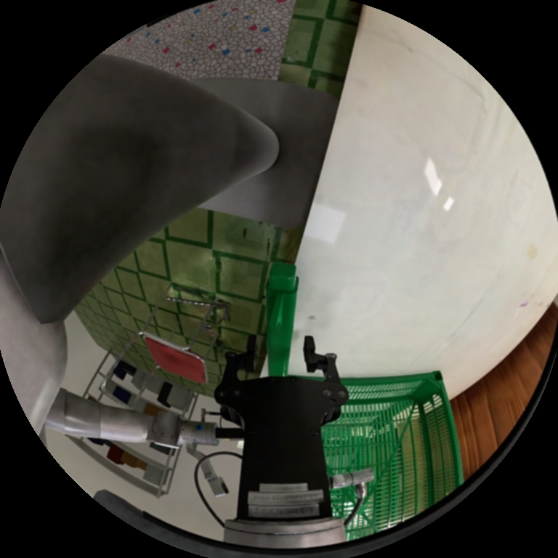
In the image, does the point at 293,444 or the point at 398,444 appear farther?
the point at 398,444

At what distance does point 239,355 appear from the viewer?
0.510ft

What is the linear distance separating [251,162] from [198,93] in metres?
0.177

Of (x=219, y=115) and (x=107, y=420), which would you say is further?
(x=107, y=420)

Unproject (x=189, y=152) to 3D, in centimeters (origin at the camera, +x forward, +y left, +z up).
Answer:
(10.4, 6.0, 8.5)

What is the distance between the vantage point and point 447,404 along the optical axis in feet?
0.582

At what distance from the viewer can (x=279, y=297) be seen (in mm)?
132

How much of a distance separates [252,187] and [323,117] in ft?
1.022

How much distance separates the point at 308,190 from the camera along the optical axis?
0.565 meters

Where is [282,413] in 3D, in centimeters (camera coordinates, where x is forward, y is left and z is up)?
(10.0, -0.2, -8.1)

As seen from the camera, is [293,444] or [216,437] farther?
[216,437]

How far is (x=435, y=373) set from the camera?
0.229 metres

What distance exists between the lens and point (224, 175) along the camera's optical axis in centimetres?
19.4

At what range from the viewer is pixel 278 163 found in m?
0.526

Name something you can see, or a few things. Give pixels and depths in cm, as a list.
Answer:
- red chair [195,369]: 99.2 cm
- green plastic organizer [418,392]: 23.4 cm

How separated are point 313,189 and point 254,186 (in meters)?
0.184

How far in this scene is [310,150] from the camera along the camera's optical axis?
1.610ft

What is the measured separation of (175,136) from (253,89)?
0.557m
